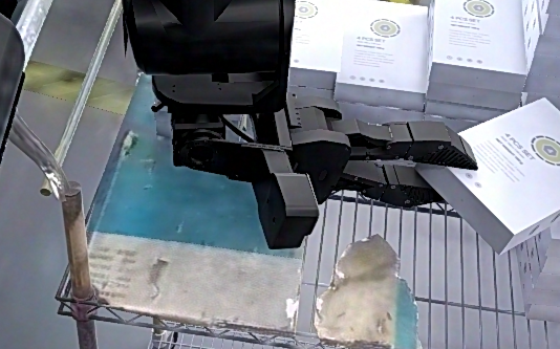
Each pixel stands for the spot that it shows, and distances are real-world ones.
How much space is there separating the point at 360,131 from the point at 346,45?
457mm

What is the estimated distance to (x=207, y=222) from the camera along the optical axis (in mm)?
1220

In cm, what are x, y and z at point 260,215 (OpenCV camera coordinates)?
(-1.5, 3.3, 78.4)

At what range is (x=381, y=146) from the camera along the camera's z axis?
33.29 inches

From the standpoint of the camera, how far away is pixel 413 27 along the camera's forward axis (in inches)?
51.34

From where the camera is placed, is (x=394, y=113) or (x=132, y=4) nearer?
(x=132, y=4)

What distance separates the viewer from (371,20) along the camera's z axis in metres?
1.309

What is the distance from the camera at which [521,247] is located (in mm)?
1168

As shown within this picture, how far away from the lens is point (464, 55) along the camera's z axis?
117.0 cm

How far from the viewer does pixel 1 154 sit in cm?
48.5

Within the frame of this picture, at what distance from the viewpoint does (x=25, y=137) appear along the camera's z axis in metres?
0.975

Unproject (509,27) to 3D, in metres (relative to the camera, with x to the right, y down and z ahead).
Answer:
(0.287, -0.184, 1.218)

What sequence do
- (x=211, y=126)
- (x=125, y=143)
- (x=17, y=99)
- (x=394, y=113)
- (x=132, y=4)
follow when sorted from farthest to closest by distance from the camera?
(x=125, y=143)
(x=394, y=113)
(x=211, y=126)
(x=132, y=4)
(x=17, y=99)

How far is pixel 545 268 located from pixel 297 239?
426mm

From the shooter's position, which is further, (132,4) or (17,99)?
(132,4)

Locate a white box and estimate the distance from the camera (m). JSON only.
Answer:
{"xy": [513, 196], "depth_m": 0.869}

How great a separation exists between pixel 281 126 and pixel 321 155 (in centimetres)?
4.1

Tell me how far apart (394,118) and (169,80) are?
507 millimetres
